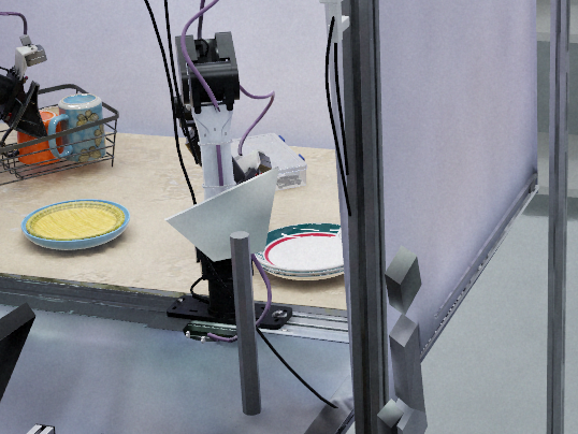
<question>What's the camera depth reading for the blue plate at (100, 240)?</question>
<answer>3.32 metres.</answer>
<question>i need the depth for the yellow plate at (60, 221)</question>
<answer>3.43 metres.</answer>
<question>Quick one: the surface at (309, 96) nearer the lens than the surface at (467, 104)?</question>
<answer>No.</answer>
<question>I'd like the distance from the camera to the surface at (293, 149).</question>
<answer>3.75 metres.</answer>
<question>Give me the range from the camera to the surface at (67, 310).</question>
<answer>3.10 metres.</answer>
<question>camera distance: the surface at (285, 135) less than the surface at (380, 263)?</question>
<answer>No.</answer>
<question>Less than 8 metres between the lens and the surface at (289, 201)?</question>
<answer>Yes.</answer>
